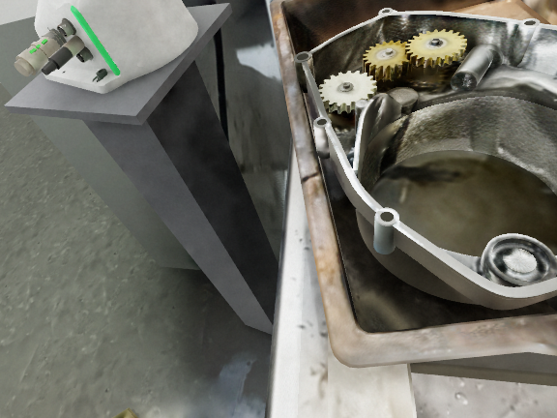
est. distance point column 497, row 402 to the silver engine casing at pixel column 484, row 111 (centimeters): 36.4
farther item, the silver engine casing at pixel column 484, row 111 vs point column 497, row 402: point column 497, row 402
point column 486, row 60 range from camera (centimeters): 25.5
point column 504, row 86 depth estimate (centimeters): 24.8
